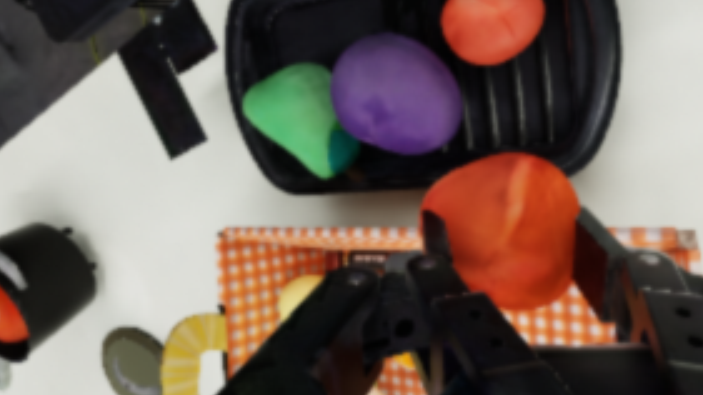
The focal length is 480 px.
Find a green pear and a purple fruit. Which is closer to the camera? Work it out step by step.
Green pear: at (313, 121), depth ≈ 30.3 cm
Purple fruit: at (401, 78), depth ≈ 26.3 cm
Compare the depths: 26.3 < 30.3
Closer: purple fruit
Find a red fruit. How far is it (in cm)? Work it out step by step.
Location: (516, 238)
Edges: (475, 160), (555, 301)
Apparent span = √((555 − 475)² + (301 − 160)²) = 162 px
Real span ≈ 5.1 cm
Distance = focal length × real span / apparent span = 480 × 5.1 / 162 = 15.1 cm
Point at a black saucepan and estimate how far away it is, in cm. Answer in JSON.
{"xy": [48, 258], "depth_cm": 45.2}
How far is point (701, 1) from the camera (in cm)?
25.9
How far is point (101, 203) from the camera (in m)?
0.476
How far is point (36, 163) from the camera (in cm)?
49.8
